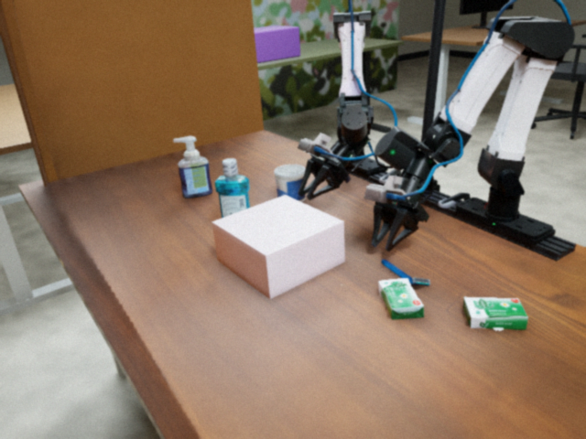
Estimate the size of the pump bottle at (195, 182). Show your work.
Real span: about 10.3 cm
Edge pixels: (192, 161), (198, 197)
Span in pixels = sqrt((198 - 192)^2 + (197 - 161)^2) = 36 px
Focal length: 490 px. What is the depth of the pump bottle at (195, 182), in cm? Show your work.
Depth = focal length * real span / span in pixels = 490 * 10.3 / 36 = 140.2 cm
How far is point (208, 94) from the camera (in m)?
1.721
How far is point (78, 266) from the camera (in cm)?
104.8
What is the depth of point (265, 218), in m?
0.993
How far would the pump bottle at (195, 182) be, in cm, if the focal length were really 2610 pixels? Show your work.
Depth = focal length * real span / span in pixels = 2610 * 10.3 / 36 = 746.8 cm
